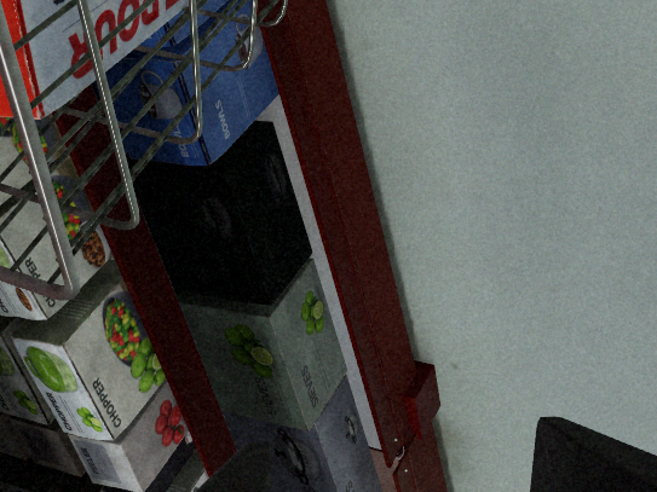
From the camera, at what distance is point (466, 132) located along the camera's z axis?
4.218ft

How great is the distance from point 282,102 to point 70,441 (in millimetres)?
432

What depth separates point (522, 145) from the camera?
49.62 inches

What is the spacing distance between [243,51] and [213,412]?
15.13 inches

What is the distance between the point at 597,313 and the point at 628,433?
0.22 m

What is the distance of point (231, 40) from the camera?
1.10 m

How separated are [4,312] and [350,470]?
0.73 m

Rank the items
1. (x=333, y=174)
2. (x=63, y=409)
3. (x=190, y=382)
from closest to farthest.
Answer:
(x=63, y=409)
(x=190, y=382)
(x=333, y=174)

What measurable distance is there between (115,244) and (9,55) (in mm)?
572

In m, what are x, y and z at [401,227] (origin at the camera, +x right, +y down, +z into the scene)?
(0.098, -0.025, 1.438)

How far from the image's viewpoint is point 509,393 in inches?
60.96

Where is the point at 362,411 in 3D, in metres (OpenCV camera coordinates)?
(0.049, 0.240, 1.528)

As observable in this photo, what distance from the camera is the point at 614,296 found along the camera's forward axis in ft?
4.40

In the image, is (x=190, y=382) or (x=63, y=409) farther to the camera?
(x=190, y=382)

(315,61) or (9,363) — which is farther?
(315,61)

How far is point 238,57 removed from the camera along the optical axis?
111.6 centimetres

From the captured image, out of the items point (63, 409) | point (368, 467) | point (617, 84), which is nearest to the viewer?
point (63, 409)

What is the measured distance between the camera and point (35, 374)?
3.140ft

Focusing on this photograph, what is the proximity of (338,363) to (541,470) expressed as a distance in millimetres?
1333

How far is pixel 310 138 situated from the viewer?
1233mm

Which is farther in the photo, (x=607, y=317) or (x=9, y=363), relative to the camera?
(x=607, y=317)

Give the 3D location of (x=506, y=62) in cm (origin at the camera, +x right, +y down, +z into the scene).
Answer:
(20.0, -20.7, 119.8)

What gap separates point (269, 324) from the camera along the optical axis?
1.30 meters
